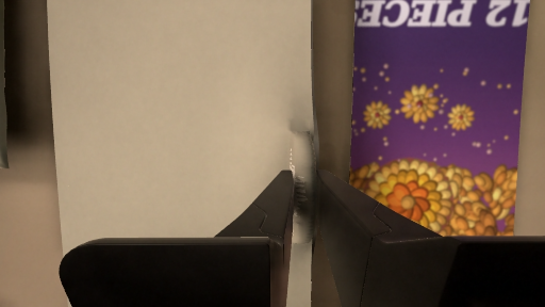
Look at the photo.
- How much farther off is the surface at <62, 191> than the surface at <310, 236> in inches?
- 1.8 inches behind.
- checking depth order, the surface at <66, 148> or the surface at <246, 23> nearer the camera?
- Pretty sure it's the surface at <246, 23>.
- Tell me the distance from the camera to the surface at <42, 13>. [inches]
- About 6.0 inches from the camera.
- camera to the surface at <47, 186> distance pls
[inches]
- About 6.3 inches from the camera.
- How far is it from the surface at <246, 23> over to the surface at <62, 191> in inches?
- Somewhere around 5.3 inches.
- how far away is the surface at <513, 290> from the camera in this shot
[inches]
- Roughly 1.5 inches.
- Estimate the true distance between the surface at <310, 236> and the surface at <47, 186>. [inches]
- roughly 6.2 inches
